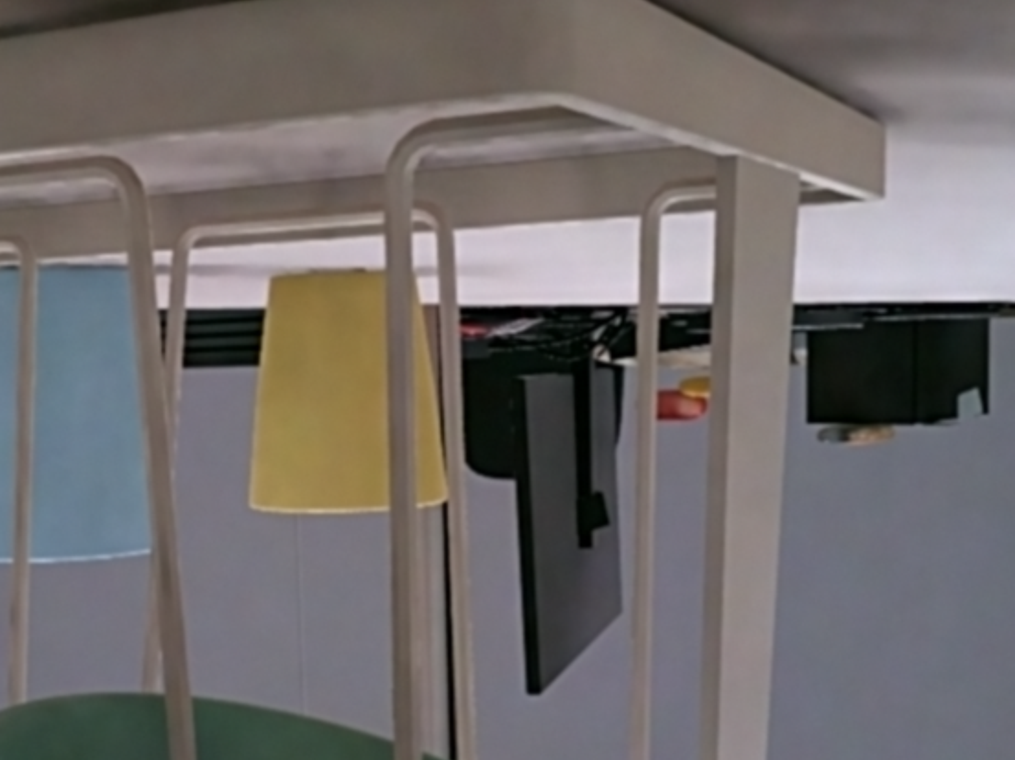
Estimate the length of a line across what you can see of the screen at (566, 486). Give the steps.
Actual span ≈ 32.2 cm
Endpoints: (561, 372), (575, 660)
Span in pixels = √((575 - 561)² + (660 - 372)²) = 288 px
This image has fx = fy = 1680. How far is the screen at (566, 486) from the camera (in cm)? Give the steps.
Depth = focal length · actual span / span in pixels = 1680 · 32.2 / 288 = 187.8 cm
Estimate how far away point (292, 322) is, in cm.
58.9
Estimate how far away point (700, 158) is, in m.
0.234
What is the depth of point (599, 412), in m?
2.041
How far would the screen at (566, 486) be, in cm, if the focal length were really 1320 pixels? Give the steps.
Depth = focal length · actual span / span in pixels = 1320 · 32.2 / 288 = 147.6 cm
